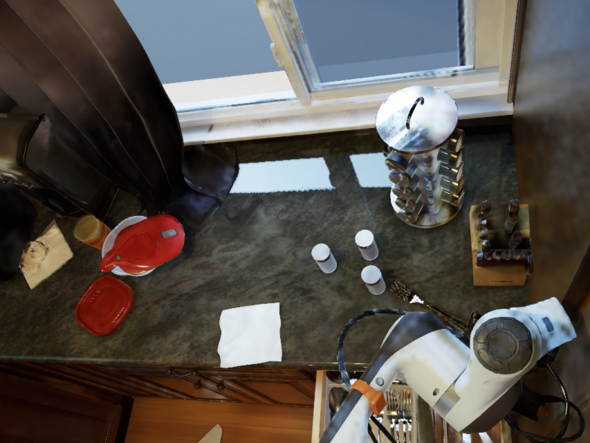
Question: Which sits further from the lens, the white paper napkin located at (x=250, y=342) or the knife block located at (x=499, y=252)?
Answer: The white paper napkin

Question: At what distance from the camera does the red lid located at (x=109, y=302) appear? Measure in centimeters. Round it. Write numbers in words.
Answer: One hundred forty-five centimetres

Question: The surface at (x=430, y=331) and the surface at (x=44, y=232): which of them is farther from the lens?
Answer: The surface at (x=44, y=232)

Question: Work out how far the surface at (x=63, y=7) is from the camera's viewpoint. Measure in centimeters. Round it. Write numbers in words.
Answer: One hundred seven centimetres

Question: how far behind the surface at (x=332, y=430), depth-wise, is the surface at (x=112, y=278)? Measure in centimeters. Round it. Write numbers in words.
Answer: Eighty-two centimetres

